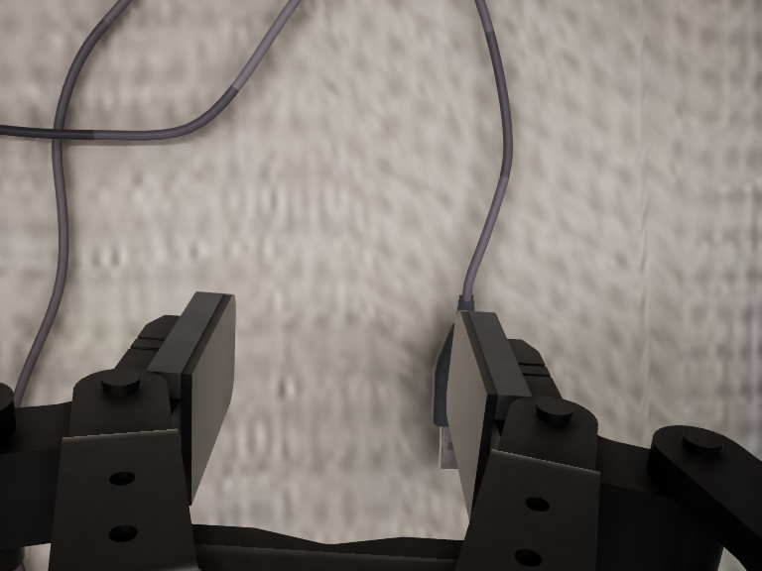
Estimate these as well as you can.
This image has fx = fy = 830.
So how far away from us is the mouse cable at pixel <200, 121> in this picture in centimeters? 22.2
If the hand keeps moving straight where it points, how far until the fingertips are level with the point at <40, 32> in centimeters? 9.6
Sideways distance, fingertips to the mouse cable at pixel <200, 121> in centimeters? Use signs: + is right. -4.0
For the fingers to point straight at the point at <40, 32>, how much horizontal and vertical travel is needed in centimeters? Use signs: + is right and up. -8.4, 5.4
how much do i slide the jaws over and up or down so they're lined up on the point at <121, 57>
Give it in centimeters. Use signs: + is right and up. -6.2, 4.7
How much space is there between your fingertips and the point at <103, 338> in centimeters? 10.6
The mouse cable at pixel <200, 121> relative to the end effector axis, up/down, as seen from the wrist camera in centimeters? Use signs: + is up. 3.1
How far ahead, along the approach direction, is the point at <121, 57> from the gripper fingers in centimeters? 9.5
